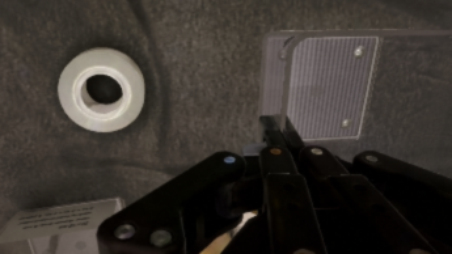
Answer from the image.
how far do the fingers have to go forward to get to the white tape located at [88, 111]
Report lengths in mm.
45 millimetres
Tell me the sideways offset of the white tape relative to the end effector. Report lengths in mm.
110 millimetres left
